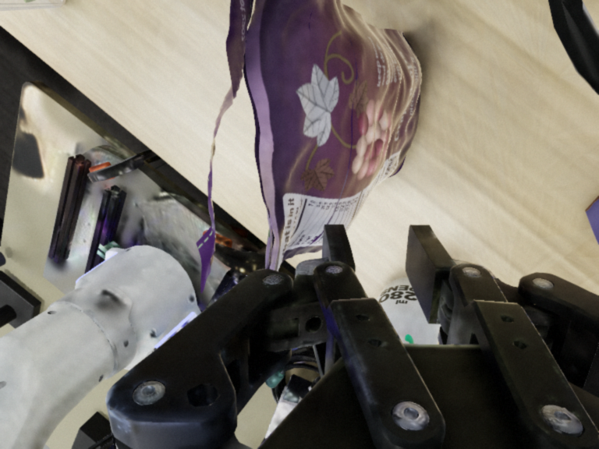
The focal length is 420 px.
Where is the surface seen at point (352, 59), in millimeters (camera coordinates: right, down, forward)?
(28, -89, 225)

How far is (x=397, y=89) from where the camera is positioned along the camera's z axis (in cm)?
28.4

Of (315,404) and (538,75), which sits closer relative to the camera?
(315,404)

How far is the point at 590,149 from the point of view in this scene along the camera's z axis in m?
0.32

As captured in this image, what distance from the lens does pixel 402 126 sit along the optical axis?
1.108 feet

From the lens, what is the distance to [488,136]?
349 millimetres

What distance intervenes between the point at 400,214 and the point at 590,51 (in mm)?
339

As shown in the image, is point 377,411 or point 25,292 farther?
point 25,292

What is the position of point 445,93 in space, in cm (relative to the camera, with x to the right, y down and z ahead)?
(12.2, -10.9, 34.8)

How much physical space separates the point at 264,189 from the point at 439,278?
102 mm

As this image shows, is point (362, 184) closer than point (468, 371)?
No

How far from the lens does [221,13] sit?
0.40 m

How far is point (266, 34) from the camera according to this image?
0.19 metres

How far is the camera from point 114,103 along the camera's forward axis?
0.49m

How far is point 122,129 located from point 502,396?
175.7 cm

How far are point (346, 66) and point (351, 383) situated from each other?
18.2 cm

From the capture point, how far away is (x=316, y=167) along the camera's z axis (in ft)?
0.77
